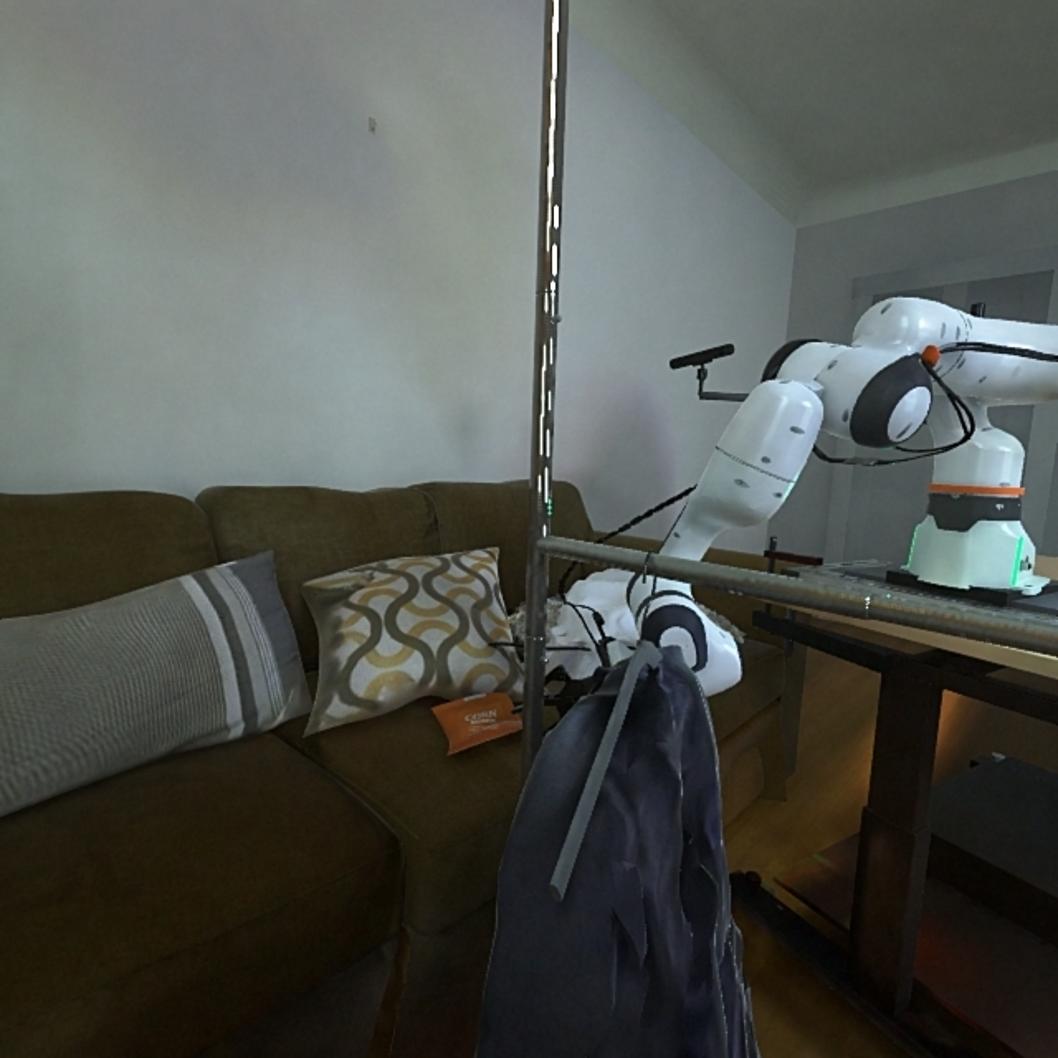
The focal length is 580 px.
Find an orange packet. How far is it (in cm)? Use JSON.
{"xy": [485, 714], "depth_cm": 99.0}
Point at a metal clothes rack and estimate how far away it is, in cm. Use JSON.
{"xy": [554, 28], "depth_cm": 55.1}
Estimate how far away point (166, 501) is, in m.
1.17
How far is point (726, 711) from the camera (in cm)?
134.6
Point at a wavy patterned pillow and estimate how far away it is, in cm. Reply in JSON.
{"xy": [433, 632], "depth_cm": 108.3}
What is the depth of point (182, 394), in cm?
137.0
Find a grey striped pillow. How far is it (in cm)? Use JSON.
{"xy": [128, 671], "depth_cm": 86.7}
